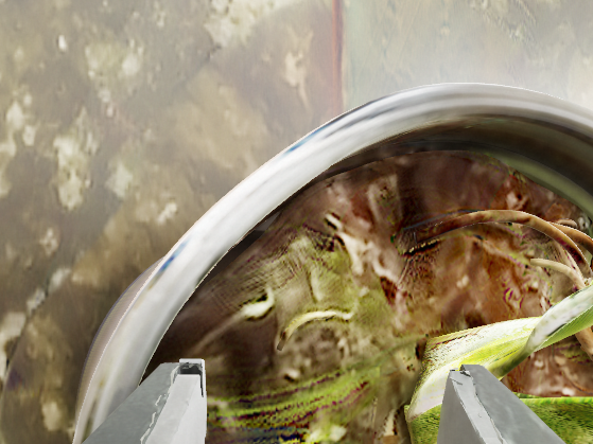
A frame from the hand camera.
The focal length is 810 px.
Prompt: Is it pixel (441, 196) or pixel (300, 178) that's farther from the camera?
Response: Pixel (441, 196).

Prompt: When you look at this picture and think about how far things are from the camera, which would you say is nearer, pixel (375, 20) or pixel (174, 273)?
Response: Pixel (174, 273).

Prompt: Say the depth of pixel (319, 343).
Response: About 13.5 cm.

